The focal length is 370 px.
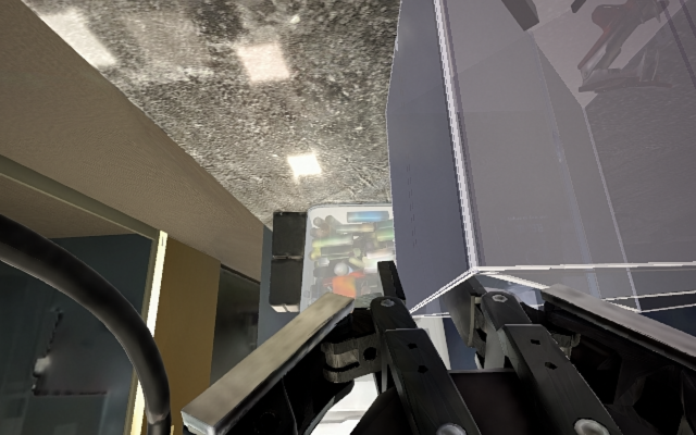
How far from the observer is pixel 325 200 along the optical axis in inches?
17.68

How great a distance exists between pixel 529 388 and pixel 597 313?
0.133 feet

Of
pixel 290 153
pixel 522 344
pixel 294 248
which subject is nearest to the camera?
pixel 522 344

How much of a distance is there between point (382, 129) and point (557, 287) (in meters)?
0.212

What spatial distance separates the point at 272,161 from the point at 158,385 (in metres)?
0.291

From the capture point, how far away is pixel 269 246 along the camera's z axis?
30.45 inches

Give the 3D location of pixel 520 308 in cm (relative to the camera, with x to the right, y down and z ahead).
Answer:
(5.4, 2.9, 11.7)

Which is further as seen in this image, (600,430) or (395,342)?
(395,342)

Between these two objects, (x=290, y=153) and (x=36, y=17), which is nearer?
(x=290, y=153)

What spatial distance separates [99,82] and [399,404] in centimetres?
182.8

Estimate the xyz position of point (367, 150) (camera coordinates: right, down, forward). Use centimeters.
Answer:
(1.7, -6.1, 33.8)

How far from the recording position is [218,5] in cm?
19.3

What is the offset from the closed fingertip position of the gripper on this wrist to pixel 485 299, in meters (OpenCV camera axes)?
(0.013, -0.001, -0.047)

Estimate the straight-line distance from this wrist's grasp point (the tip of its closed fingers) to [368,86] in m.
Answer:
0.147

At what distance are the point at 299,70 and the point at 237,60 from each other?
0.126ft

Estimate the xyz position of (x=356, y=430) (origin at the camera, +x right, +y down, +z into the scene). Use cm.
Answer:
(0.2, 4.6, 8.1)

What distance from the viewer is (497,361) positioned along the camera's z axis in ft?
0.346

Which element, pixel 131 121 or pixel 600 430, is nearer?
pixel 600 430

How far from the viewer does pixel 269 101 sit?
0.879ft

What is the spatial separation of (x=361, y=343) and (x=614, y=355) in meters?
0.074

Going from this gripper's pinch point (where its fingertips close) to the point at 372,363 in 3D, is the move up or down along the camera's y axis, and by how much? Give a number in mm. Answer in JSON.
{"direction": "down", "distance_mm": 19}

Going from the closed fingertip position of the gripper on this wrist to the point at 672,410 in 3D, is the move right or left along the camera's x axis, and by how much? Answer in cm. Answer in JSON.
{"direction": "right", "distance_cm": 5.3}

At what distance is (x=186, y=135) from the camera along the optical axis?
0.307 meters

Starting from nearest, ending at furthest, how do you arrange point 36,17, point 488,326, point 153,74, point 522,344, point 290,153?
point 522,344
point 488,326
point 153,74
point 290,153
point 36,17

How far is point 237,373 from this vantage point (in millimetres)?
86

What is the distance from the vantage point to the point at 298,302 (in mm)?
448

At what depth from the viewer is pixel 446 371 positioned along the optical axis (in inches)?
3.31
